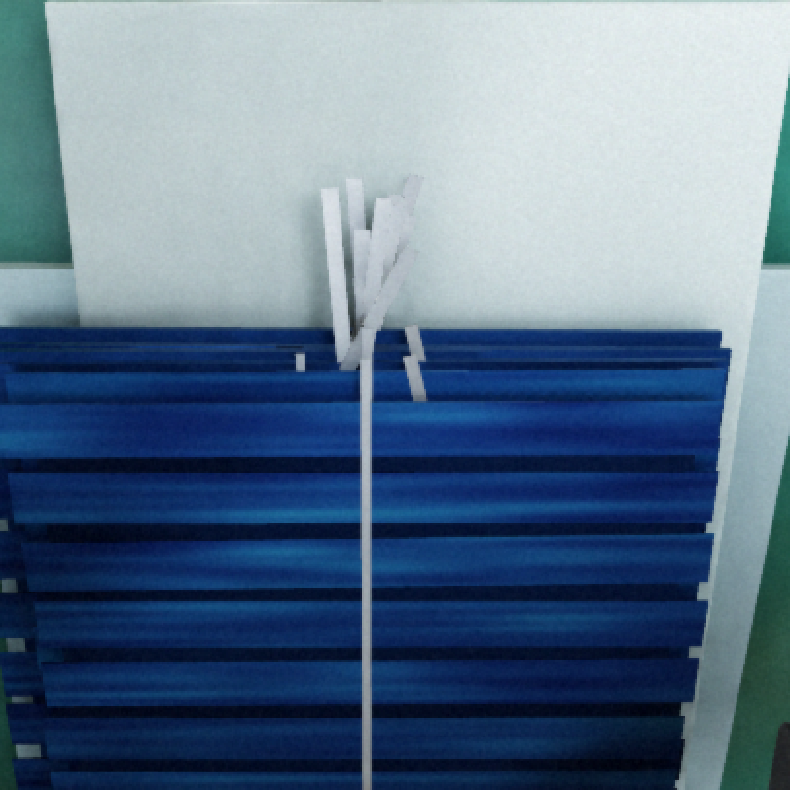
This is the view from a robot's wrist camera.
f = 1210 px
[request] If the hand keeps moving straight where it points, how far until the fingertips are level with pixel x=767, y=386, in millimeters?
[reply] 24
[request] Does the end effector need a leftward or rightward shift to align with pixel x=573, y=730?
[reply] right
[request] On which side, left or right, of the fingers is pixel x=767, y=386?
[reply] right
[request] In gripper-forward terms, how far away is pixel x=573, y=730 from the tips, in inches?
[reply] 0.4
